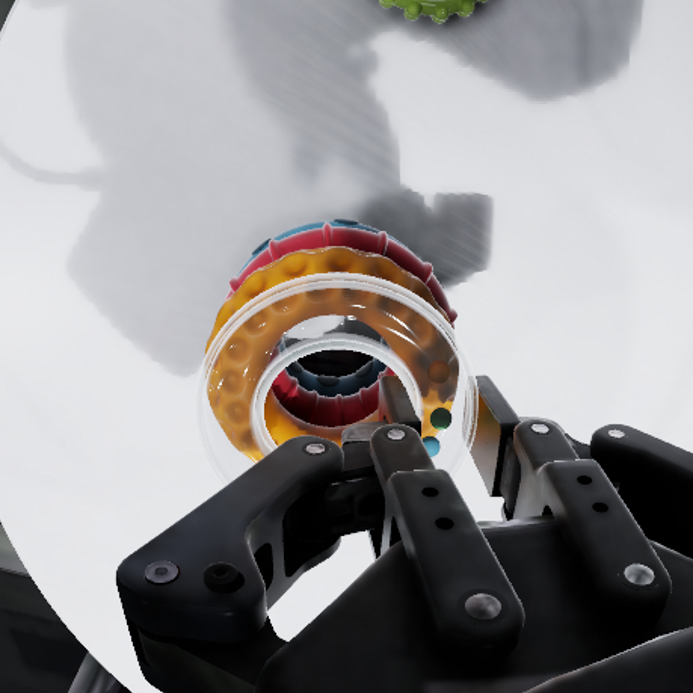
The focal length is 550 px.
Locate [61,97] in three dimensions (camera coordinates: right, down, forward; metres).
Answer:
(-0.132, -0.115, 0.213)

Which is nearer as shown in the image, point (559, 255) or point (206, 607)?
point (206, 607)

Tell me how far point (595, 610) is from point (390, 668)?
1.29 inches

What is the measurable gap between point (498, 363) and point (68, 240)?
217 mm

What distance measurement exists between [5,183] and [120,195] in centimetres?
6.4

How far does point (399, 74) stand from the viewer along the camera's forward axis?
218 mm

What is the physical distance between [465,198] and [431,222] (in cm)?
1.9

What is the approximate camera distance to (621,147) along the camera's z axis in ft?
0.758

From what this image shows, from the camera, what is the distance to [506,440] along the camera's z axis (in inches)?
5.26

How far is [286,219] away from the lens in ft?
0.779

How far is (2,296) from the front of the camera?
0.797ft

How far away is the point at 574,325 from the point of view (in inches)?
10.18

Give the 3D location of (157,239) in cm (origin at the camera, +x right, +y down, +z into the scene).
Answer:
(-8.6, -4.8, 23.8)

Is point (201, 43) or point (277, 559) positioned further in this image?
point (201, 43)

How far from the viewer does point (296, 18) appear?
20.9 centimetres

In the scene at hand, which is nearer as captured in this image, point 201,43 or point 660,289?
point 201,43

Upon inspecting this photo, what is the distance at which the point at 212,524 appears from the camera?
0.090 metres
